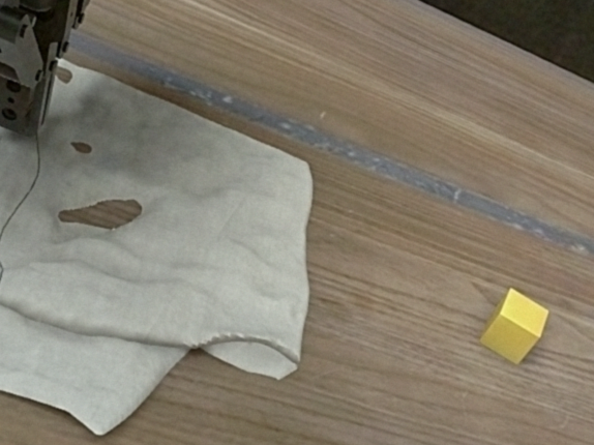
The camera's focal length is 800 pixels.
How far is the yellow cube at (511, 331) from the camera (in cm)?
43.9
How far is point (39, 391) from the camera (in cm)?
29.5
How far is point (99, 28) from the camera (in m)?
0.472
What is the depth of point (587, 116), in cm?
69.0
